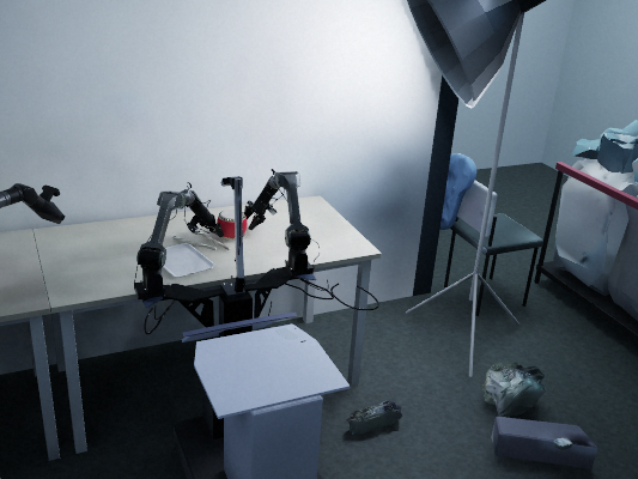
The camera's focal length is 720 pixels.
**Report the depth value at the white tray at (192, 258).**
10.3 feet

**Report the depth value at pixel (1, 394).**
11.2 feet

**Report the depth value at pixel (455, 329).**
13.6 feet

